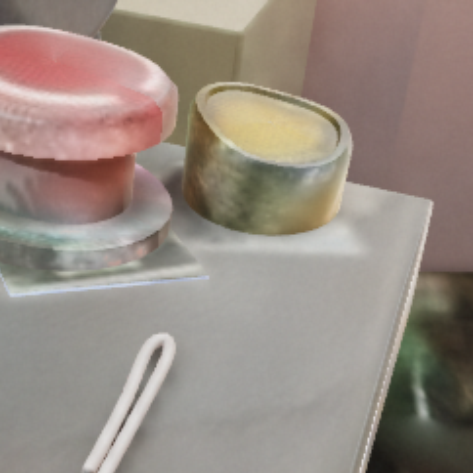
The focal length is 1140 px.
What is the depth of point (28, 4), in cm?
41.5
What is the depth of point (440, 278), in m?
1.405
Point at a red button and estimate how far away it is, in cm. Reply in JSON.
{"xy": [88, 108], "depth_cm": 17.1}
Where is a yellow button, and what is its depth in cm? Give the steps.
Pixel: (231, 167)
Opposite edges: (185, 145), (345, 179)
Span in pixels = sqrt((345 - 185)^2 + (179 - 145)^2) = 164 px
Physical span: about 2.9 cm
Distance = focal length * physical span / span in pixels = 1140 * 2.9 / 164 = 20.2 cm
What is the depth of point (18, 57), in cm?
18.2
